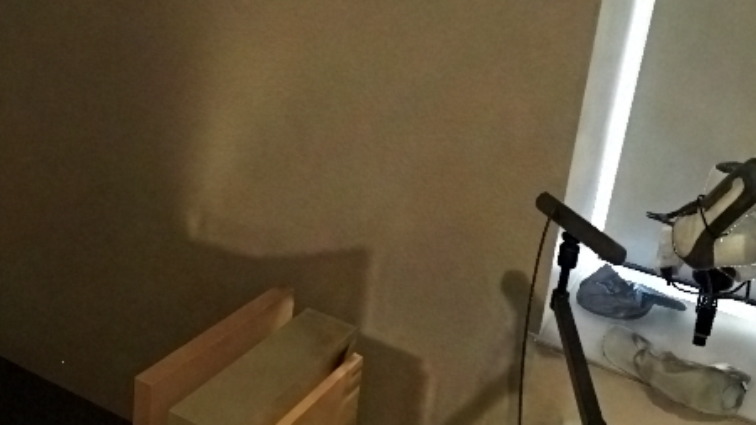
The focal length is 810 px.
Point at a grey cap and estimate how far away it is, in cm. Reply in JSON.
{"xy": [662, 375], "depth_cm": 149.5}
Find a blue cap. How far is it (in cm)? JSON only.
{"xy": [624, 303], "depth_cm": 167.4}
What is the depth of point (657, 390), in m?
1.491
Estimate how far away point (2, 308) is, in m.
2.326
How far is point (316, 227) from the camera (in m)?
1.802
